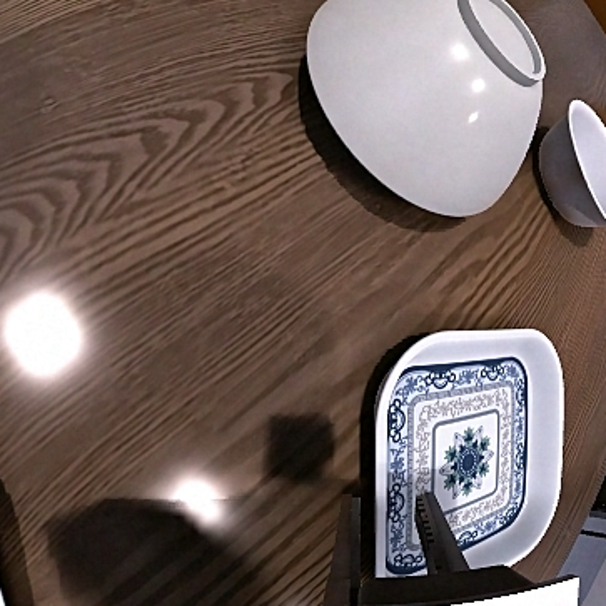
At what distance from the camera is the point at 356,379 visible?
17.8cm

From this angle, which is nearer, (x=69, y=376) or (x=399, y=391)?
(x=69, y=376)

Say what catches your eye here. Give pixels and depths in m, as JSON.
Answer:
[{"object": "medium white bowl", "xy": [590, 152], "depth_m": 0.273}, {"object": "large white bowl", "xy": [459, 84], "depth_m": 0.124}]

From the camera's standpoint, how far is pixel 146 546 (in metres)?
0.13

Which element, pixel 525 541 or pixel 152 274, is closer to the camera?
pixel 152 274

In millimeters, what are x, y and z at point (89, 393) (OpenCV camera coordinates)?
(-80, 36, 131)

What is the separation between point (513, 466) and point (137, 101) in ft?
0.95

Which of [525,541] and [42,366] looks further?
[525,541]

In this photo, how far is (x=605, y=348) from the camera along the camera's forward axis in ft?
0.96

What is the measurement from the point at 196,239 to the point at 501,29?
16.5 cm

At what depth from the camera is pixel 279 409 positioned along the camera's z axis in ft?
0.53

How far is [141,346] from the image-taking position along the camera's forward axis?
141mm

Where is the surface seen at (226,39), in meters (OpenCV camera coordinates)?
(-0.044, -0.131, 0.165)

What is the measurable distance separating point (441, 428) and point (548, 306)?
14.1 centimetres

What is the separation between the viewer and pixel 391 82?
0.13m

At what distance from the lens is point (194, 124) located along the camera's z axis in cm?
15.6

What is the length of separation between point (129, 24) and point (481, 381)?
0.27 meters

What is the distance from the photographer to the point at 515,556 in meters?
0.18
